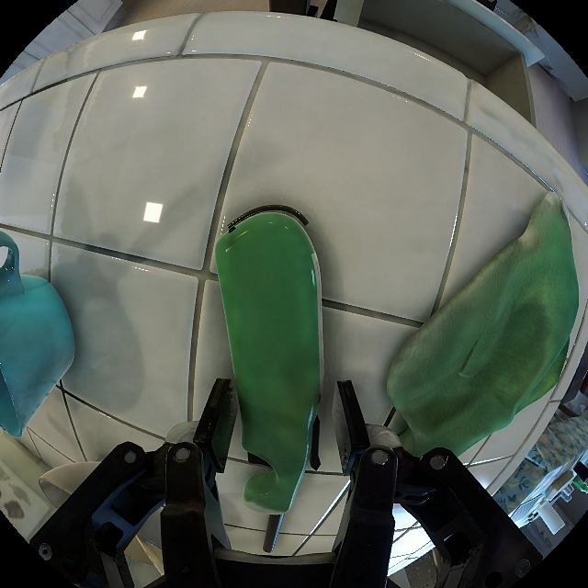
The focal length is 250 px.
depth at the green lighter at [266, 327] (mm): 88
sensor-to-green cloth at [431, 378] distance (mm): 113
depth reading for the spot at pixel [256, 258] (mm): 82
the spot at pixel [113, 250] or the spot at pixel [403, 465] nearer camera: spot at pixel [403, 465]
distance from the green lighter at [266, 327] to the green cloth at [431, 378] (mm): 91
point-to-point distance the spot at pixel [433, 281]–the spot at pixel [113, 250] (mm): 160
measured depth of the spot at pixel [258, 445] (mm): 103
